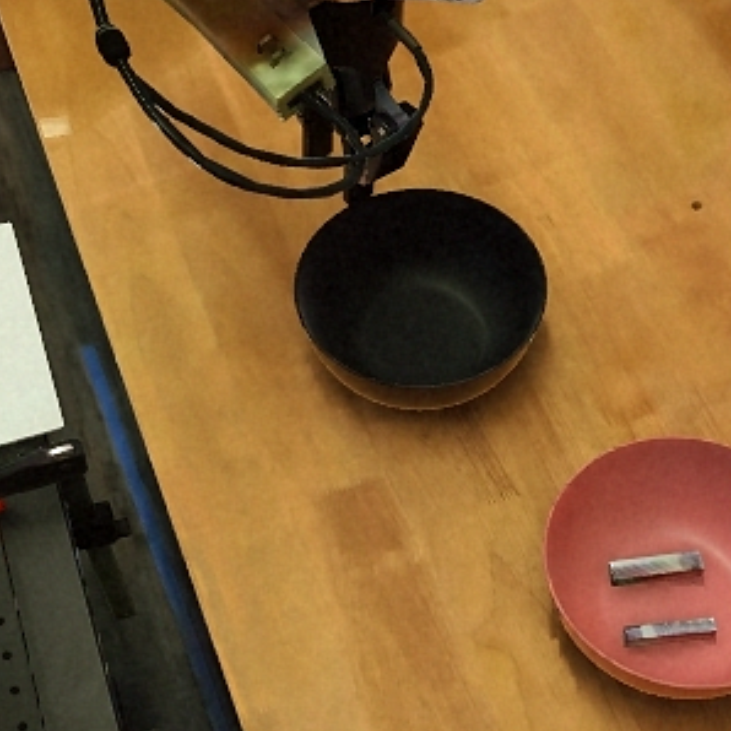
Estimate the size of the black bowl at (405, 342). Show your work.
True size ≈ 17.2 cm
Edges: (294, 299), (547, 299)
Size in the image = 547 - 294 = 253 px
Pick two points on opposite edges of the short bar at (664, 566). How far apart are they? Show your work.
True size ≈ 6.1 cm
Edges: (608, 574), (703, 562)
Size in the image = √((703 - 608)² + (574 - 562)²) = 96 px
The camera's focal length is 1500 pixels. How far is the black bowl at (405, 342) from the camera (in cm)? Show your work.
Distance from the camera = focal length × true size / size in the image = 1500 × 17.2 / 253 = 102.0 cm
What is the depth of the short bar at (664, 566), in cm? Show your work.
Distance from the camera = focal length × true size / size in the image = 1500 × 6.1 / 96 = 95.3 cm
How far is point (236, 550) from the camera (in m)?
0.979
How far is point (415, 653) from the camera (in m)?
0.937
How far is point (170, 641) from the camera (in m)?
1.750
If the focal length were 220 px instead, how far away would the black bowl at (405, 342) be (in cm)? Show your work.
Distance from the camera = focal length × true size / size in the image = 220 × 17.2 / 253 = 15.0 cm
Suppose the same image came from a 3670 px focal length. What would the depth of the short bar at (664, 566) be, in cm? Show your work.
Distance from the camera = focal length × true size / size in the image = 3670 × 6.1 / 96 = 233.2 cm
